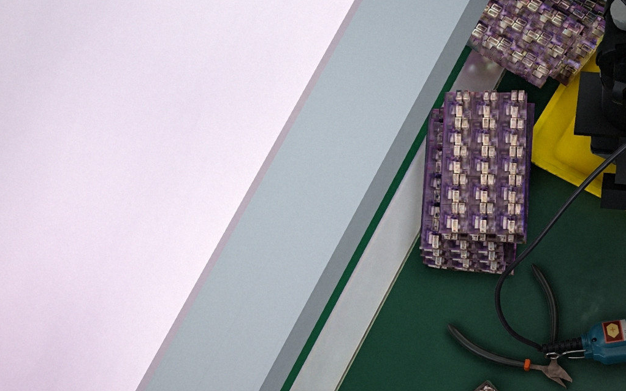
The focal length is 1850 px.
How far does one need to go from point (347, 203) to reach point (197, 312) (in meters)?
0.079

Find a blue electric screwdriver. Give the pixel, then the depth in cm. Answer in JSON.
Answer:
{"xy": [599, 341], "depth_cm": 169.8}

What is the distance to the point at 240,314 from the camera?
0.785m

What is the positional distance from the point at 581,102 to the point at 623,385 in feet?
0.866

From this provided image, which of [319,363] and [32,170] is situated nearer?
[32,170]

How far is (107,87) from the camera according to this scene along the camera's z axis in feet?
4.476

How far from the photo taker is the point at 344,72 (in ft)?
2.693

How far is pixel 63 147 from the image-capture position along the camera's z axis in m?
1.351

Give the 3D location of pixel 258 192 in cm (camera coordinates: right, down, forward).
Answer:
(-2.4, -0.1, 80.5)

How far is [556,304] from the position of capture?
1741mm

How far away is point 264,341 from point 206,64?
60.4 cm

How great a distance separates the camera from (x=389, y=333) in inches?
69.46

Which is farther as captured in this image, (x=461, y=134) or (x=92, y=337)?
(x=461, y=134)

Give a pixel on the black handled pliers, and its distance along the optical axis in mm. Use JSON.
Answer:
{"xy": [554, 368], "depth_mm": 1719}

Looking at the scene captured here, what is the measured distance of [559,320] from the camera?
5.725 feet

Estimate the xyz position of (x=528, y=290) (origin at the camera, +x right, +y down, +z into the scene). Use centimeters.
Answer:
(20.5, 9.1, 176.0)

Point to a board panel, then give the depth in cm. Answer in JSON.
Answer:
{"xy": [514, 141], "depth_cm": 174.1}

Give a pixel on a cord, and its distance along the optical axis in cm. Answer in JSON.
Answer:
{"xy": [560, 212], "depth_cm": 157.5}

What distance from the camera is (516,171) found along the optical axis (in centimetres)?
173.3

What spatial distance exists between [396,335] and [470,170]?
0.172 metres

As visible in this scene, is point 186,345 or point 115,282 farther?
point 115,282
